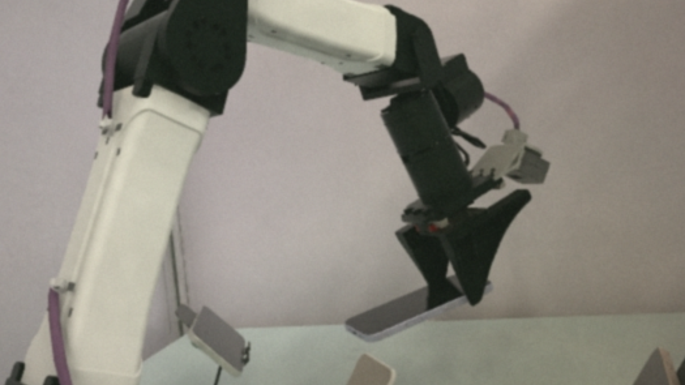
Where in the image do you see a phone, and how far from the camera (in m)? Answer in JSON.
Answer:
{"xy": [412, 307], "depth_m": 0.625}

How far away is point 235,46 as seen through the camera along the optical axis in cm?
41.8

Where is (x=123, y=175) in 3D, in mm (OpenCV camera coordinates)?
(-137, -11, 380)

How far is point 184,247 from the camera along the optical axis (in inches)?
46.67

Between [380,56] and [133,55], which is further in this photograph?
[380,56]

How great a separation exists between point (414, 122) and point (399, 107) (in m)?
0.020

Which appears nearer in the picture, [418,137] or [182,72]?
[182,72]

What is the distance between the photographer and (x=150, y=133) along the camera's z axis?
1.280 ft

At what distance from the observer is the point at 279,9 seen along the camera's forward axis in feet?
1.554

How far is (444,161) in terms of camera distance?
2.021 feet

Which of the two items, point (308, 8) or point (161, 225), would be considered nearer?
point (161, 225)

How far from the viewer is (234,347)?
0.709m

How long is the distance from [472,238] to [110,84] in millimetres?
359

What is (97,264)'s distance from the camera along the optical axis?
14.42 inches

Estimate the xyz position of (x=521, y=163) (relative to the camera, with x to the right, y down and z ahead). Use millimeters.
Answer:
(183, -30, 645)

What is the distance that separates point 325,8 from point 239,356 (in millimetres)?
395

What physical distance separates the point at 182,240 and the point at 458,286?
2.241 feet

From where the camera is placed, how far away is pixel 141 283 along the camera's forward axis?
1.265 feet
